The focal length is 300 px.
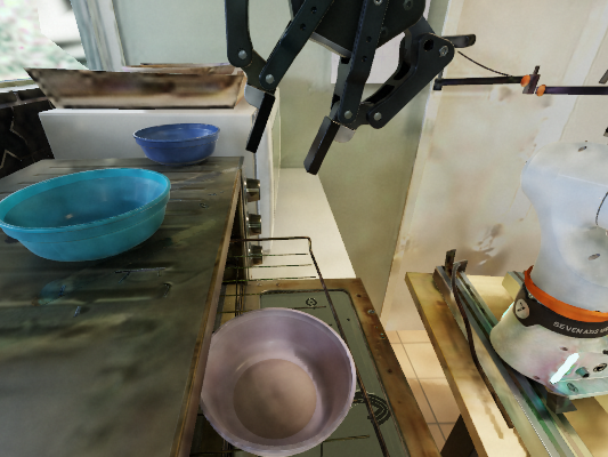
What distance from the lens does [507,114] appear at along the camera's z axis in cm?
118.2

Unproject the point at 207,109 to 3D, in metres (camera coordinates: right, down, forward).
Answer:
(-0.177, -0.215, 0.534)

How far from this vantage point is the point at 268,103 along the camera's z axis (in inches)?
7.15

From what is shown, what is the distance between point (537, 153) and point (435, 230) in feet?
3.056

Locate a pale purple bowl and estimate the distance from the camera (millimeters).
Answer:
[250, 375], 254 millimeters

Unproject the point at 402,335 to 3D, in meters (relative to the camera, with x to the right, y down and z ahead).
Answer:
(0.526, 0.583, 1.696)

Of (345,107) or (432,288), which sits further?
(432,288)

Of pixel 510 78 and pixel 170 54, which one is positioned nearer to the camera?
pixel 510 78

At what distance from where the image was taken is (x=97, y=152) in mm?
515

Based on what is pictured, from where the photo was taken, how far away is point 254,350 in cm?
27.1

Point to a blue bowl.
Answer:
(176, 142)

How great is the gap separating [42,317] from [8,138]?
1.843ft

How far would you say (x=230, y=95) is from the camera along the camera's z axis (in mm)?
522

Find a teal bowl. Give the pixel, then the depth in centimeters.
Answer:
[71, 205], 25.3 centimeters

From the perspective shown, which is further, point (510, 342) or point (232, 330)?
point (510, 342)

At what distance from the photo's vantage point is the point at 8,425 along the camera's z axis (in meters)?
0.115

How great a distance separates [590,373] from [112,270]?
0.752 meters

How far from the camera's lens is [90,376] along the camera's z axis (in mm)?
136

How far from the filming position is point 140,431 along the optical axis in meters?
0.117

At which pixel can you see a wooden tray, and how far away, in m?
(225,91), 0.517 m

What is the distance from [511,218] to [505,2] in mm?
833
